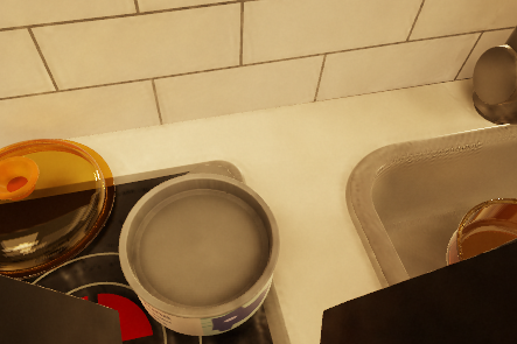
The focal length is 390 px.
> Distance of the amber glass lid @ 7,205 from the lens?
18cm
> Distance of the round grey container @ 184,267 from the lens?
16cm
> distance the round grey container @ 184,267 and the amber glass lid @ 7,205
9cm
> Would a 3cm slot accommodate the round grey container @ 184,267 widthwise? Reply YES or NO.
NO
